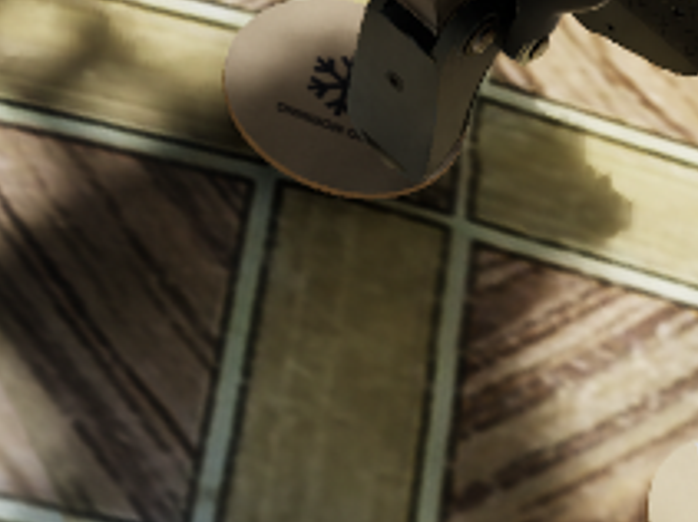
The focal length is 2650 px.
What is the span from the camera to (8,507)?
486mm

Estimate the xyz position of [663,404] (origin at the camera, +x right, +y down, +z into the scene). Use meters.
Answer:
(0.064, 0.030, 0.541)

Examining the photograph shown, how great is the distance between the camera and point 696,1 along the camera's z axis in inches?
20.26

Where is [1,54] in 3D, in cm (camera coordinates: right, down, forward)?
(-7.1, -4.3, 54.9)

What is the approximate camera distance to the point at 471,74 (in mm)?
473

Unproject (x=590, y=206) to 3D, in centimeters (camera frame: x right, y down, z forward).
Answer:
(5.2, -1.2, 56.7)

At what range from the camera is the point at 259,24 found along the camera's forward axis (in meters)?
0.569

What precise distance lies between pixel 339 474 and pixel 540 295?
67mm

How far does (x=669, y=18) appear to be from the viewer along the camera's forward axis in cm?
52.0

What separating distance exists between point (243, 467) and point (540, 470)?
6.1 centimetres

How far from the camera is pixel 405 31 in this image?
18.19 inches

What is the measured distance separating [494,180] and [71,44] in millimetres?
94

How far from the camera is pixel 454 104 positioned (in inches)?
18.80

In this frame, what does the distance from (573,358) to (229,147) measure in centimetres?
8.4

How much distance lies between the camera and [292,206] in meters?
0.545

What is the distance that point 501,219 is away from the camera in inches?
21.98

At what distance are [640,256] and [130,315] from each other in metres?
0.114

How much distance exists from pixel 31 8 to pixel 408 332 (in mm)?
106
